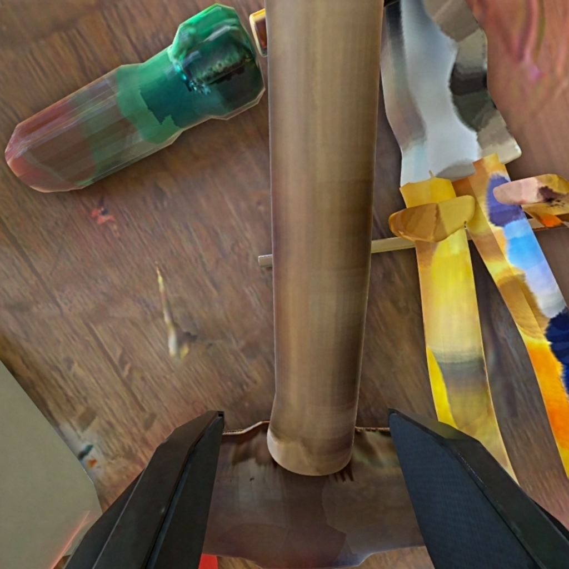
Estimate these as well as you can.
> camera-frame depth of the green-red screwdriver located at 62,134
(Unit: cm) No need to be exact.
About 9 centimeters.
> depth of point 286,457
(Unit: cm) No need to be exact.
About 9 centimeters.
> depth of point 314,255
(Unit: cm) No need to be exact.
About 7 centimeters.
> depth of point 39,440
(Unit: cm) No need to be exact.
About 12 centimeters.
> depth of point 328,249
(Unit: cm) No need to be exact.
About 7 centimeters.
